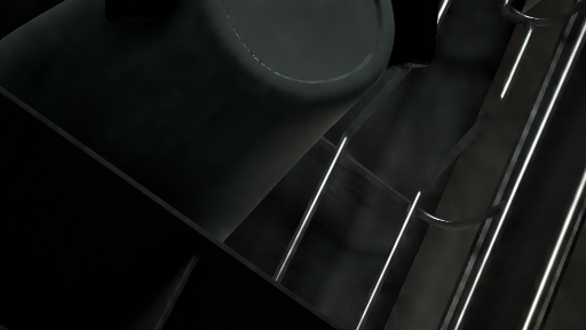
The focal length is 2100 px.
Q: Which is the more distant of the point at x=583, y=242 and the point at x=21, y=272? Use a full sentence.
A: Between the point at x=583, y=242 and the point at x=21, y=272, the one lying at greater depth is the point at x=583, y=242.
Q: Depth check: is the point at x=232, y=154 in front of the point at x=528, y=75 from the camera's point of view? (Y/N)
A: Y
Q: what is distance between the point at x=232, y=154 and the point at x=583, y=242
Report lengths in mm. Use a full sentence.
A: Taking depth into account, the point at x=232, y=154 and the point at x=583, y=242 are 277 millimetres apart.
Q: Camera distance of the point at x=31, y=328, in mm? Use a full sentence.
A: The camera sees the point at x=31, y=328 at a depth of 562 millimetres.
